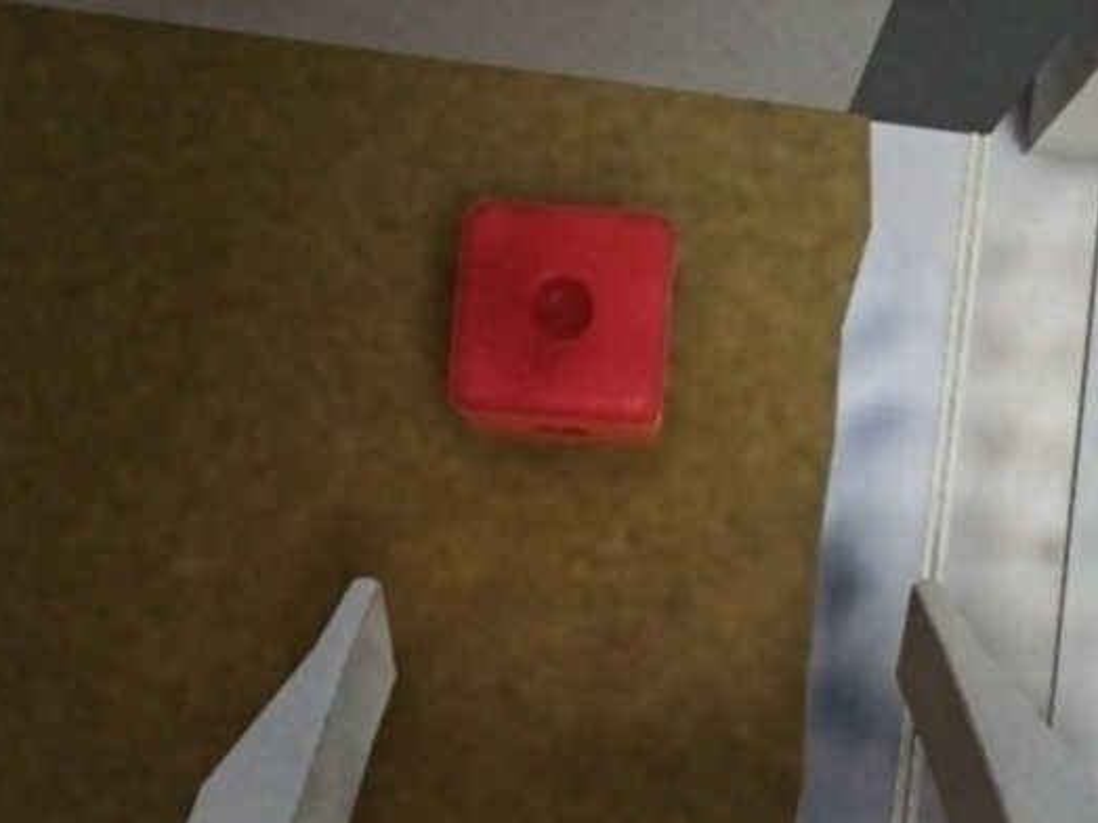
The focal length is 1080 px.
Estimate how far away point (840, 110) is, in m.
0.20
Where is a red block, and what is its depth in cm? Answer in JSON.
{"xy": [582, 336], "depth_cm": 16.6}
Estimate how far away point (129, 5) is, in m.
0.20
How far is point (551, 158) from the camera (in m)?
0.20
